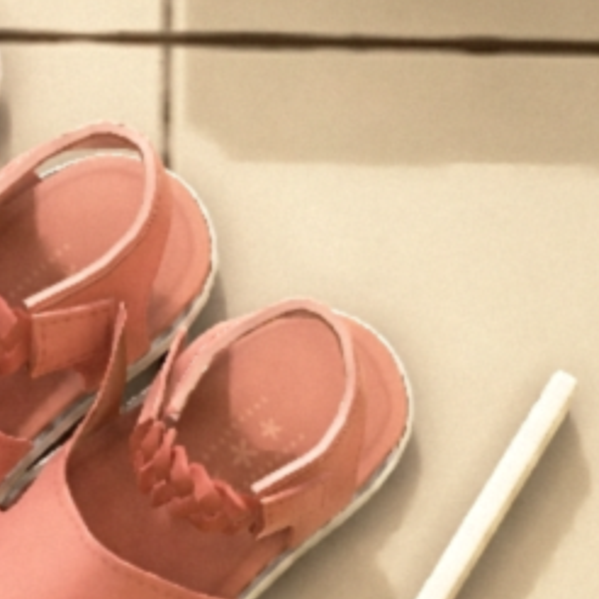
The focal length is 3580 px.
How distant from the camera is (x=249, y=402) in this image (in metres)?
0.956

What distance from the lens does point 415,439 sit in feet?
3.193

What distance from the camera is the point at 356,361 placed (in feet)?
2.985

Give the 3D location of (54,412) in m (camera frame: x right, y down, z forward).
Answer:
(-0.065, 0.030, 0.957)

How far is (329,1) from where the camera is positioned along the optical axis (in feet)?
3.324

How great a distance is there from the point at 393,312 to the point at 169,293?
64 millimetres

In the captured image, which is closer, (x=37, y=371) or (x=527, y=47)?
(x=37, y=371)

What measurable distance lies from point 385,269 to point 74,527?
13.0 cm

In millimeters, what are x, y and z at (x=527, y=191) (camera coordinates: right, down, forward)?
(63, -30, 997)

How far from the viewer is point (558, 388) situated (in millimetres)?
953

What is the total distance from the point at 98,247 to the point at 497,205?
113 mm

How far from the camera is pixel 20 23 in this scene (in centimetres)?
100.8

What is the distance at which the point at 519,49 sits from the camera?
39.76 inches

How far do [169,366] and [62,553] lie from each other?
55 mm

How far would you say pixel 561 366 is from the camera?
981 mm
